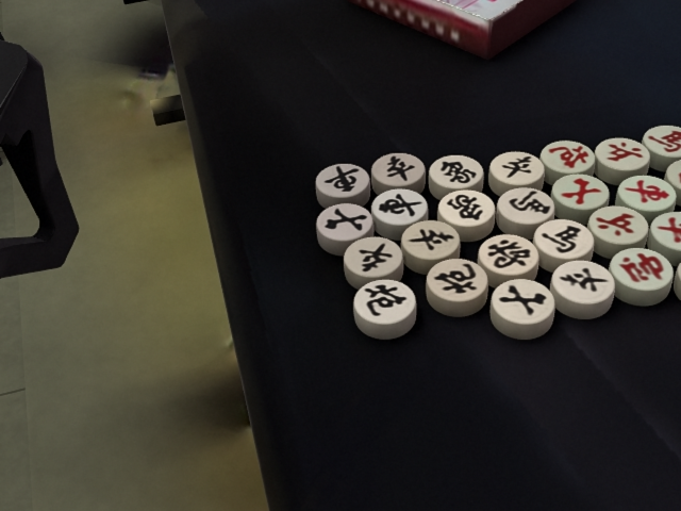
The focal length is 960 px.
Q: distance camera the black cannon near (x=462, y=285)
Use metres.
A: 0.409 m.
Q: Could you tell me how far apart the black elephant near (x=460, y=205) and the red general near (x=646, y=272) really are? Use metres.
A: 0.089 m.
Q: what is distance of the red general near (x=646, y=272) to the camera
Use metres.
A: 0.409 m.
